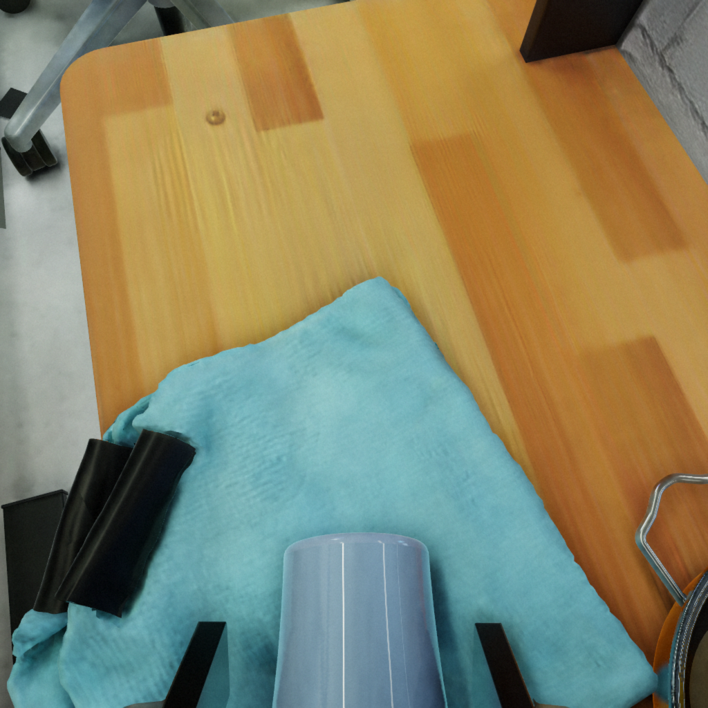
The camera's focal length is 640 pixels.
For this image, determine the depth of the spot at pixel (x=512, y=444).

Roughly 21.5 cm.

which is deeper the spot at pixel (x=159, y=19) or the spot at pixel (x=247, y=159)

The spot at pixel (x=159, y=19).

Guess how far the spot at pixel (x=25, y=79) is from the lens.

Roughly 104.9 cm.

Quick one: depth of the spot at pixel (x=101, y=169)?

Roughly 26.0 cm.

Which of the spot at pixel (x=355, y=34) and the spot at pixel (x=207, y=350) is the camera farther from?

The spot at pixel (x=355, y=34).

